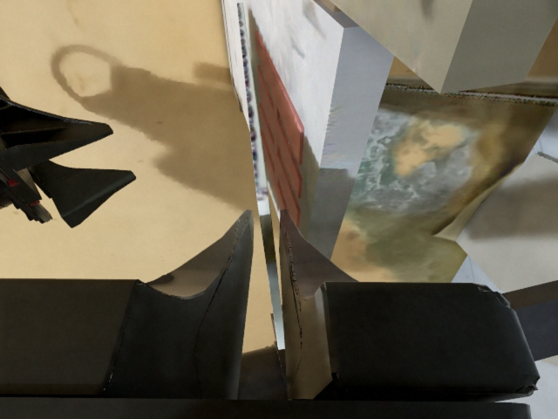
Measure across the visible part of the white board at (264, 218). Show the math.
Physical size ≈ 22.3 cm
Edge pixels: (238, 2), (281, 348)
Apparent size = √((281 - 238)² + (348 - 2)²) = 349 px
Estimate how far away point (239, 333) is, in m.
0.118
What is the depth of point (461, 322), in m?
0.034
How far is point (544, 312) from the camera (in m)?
0.337
